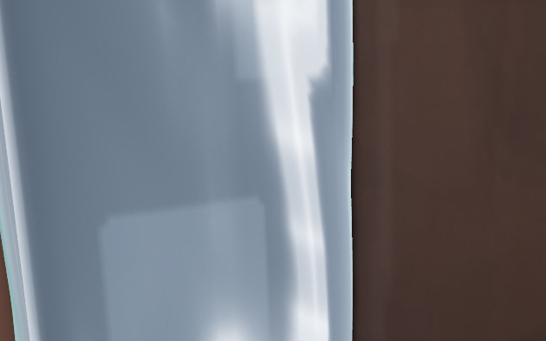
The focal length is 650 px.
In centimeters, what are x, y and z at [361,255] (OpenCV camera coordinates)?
(1.5, 1.4, 10.8)

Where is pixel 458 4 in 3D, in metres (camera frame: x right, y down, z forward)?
(0.023, -0.021, 0.085)

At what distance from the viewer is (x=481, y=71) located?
0.08m

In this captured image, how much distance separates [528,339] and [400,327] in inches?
0.95

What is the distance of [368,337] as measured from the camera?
0.11m

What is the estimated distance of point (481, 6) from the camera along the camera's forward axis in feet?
0.27

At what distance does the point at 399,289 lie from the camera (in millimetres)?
100

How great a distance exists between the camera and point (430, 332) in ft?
0.31

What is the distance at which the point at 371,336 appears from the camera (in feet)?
0.35

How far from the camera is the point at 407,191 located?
96 mm

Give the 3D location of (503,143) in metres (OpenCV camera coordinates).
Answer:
(0.027, -0.003, 0.080)

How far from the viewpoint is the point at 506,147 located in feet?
0.26

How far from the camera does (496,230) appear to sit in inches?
3.23

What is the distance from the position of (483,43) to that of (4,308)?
3.40 inches

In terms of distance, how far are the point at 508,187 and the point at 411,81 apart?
2.2 centimetres
